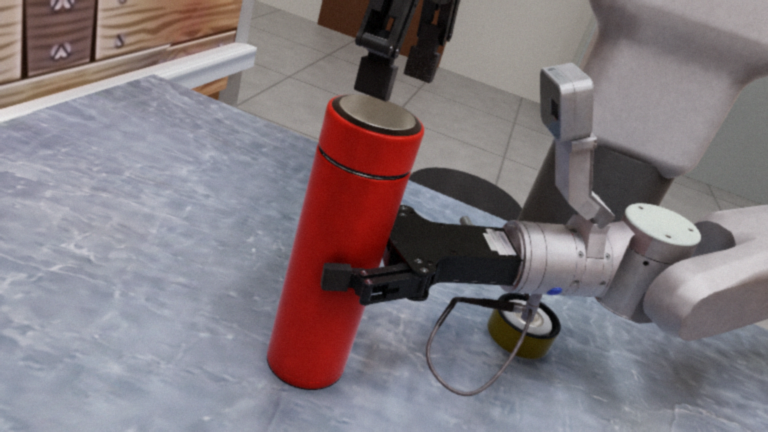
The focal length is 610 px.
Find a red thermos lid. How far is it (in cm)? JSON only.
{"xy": [384, 129], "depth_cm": 37.5}
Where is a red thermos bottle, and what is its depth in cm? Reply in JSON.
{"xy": [338, 229], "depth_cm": 40.5}
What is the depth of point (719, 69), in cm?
70.3
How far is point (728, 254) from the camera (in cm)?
46.3
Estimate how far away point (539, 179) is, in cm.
88.3
